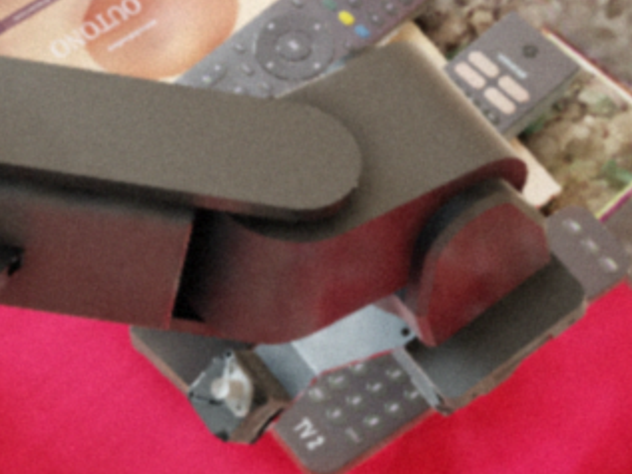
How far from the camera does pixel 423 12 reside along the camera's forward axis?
3.597ft

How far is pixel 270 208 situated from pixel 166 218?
0.032 meters

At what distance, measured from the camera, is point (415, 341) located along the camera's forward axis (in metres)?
0.871

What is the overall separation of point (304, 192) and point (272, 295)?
0.132 ft

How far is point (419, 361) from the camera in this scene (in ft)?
2.848

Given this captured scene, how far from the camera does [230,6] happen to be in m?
1.086

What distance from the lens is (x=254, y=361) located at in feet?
2.867

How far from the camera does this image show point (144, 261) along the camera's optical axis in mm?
756

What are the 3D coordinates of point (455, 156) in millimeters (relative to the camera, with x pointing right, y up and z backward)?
(45, 26, -777)

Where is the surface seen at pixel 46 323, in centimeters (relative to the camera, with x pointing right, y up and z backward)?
(-11.6, -3.7, -102.5)

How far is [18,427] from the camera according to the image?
1.002 metres

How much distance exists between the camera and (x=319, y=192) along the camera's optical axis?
2.452ft

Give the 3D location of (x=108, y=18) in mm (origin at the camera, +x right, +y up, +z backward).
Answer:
(-94, 99, -1085)

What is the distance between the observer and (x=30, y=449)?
99.7cm

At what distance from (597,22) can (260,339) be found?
362 mm
